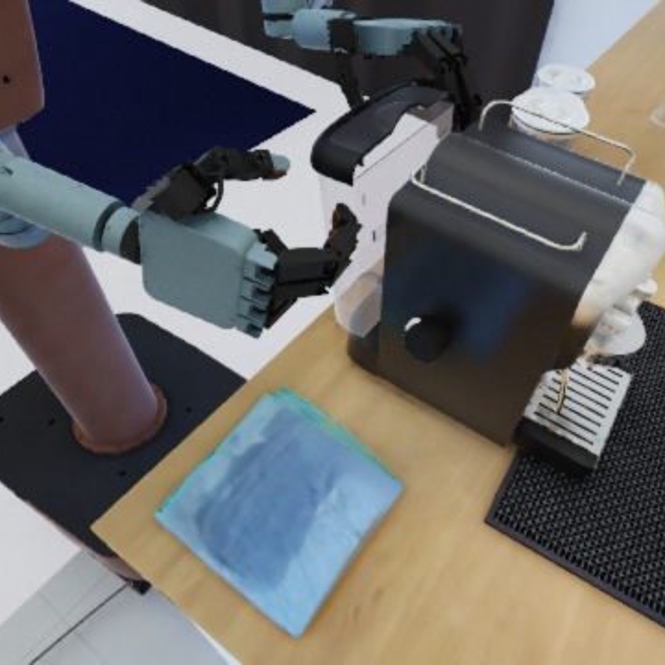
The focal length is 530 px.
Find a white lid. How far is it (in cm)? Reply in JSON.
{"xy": [571, 76], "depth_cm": 101.7}
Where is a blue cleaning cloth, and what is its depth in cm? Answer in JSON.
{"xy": [298, 473], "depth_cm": 58.7}
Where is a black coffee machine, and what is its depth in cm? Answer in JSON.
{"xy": [488, 302], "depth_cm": 48.0}
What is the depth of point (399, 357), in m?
0.624
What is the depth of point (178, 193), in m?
0.393
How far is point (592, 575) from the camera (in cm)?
54.4
